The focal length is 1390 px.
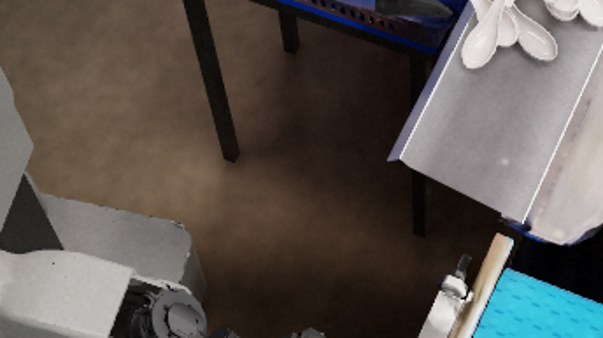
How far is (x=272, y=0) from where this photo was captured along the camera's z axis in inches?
85.26

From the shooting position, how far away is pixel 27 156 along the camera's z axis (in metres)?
1.888

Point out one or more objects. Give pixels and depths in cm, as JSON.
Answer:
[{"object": "spoon", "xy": [482, 48], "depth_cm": 180.5}, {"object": "crate stand", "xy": [204, 25], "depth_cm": 236.7}]

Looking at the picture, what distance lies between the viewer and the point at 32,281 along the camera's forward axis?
1.368 metres

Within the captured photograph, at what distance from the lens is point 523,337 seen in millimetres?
1648

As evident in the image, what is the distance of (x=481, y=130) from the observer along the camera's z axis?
1.762 m

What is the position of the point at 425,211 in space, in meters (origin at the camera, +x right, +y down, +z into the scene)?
(0.225, 0.077, 2.578)

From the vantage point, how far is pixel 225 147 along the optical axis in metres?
2.745

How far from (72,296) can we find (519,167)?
0.638 m

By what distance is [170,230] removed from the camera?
2451 mm

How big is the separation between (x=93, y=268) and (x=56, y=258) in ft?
0.132

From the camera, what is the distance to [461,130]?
1.762 meters

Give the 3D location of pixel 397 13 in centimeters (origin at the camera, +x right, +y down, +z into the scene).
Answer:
(11.4, -18.7, 167.3)
